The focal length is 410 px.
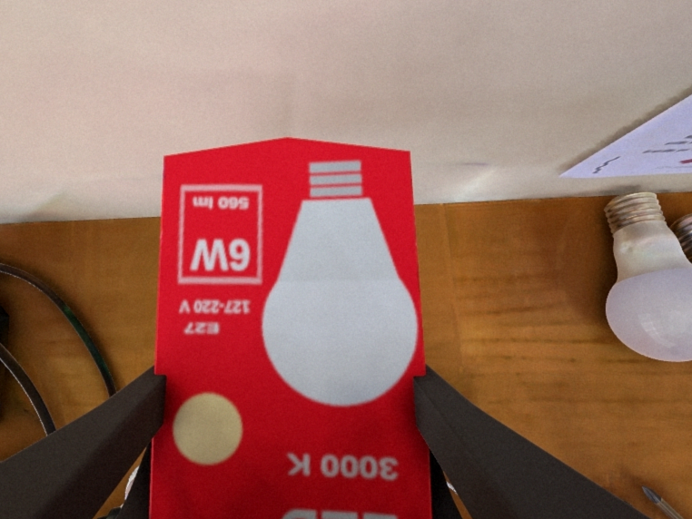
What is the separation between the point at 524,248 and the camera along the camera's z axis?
0.883 ft

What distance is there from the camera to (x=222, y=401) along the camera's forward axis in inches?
3.20

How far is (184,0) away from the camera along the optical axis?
0.294ft

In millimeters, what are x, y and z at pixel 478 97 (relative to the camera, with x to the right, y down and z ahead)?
(43, -54, 145)

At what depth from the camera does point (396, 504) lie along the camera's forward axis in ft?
0.267

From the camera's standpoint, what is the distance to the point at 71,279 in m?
0.234

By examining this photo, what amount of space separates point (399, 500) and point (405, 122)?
0.410ft

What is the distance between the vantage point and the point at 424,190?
24.1 cm

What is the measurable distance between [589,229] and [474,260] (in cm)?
7.7

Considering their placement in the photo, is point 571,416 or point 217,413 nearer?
point 217,413

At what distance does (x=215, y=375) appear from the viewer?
0.082m

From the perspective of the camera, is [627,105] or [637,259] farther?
[637,259]

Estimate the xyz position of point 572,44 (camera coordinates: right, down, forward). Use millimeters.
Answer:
(62, -59, 122)

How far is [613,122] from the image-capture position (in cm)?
17.4

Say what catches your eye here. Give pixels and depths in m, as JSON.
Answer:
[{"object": "red bulb box", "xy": [320, 311], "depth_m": 0.085}]

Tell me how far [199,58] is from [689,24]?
0.130 m

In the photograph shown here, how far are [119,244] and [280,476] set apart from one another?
0.212 meters

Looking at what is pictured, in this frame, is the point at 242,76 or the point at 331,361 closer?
the point at 331,361
